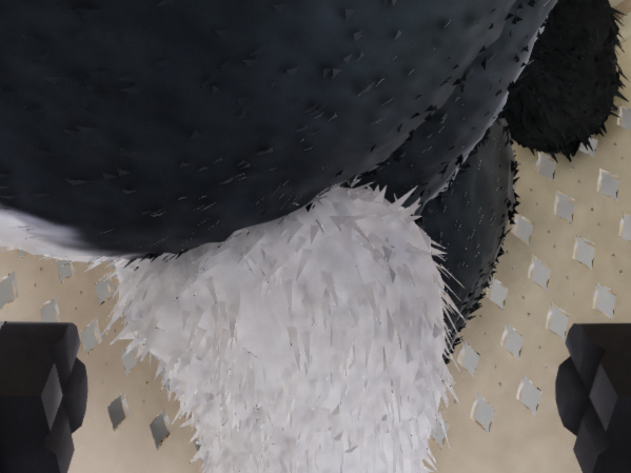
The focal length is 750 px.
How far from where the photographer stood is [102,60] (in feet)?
0.267

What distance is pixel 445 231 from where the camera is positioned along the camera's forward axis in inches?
6.20

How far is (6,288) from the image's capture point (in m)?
0.303

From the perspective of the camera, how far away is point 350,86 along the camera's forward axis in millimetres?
97

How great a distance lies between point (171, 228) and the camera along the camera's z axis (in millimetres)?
107

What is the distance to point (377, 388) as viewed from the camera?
12.4cm

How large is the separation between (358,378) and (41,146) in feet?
0.203

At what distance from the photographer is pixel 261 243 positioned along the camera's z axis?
0.386 ft

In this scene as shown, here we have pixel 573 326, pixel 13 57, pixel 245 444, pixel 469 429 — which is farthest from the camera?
pixel 469 429

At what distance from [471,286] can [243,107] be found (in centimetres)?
9.4

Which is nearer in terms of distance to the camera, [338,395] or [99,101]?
[99,101]

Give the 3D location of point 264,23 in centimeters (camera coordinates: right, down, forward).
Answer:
(-0.6, -2.4, 8.4)

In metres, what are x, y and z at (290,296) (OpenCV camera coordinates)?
(-0.004, 0.009, 0.115)

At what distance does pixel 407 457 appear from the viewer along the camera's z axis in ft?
0.464

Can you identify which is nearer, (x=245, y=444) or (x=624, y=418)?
(x=624, y=418)

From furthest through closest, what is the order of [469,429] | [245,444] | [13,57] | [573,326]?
[469,429] → [245,444] → [573,326] → [13,57]

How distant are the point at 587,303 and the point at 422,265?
0.278 ft

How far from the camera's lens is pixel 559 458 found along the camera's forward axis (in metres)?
0.174

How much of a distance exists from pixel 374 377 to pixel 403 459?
2.7 cm

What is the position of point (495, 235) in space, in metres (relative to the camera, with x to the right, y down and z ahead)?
(0.042, 0.000, 0.177)

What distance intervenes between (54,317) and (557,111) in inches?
8.66

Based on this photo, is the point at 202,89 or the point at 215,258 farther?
the point at 215,258
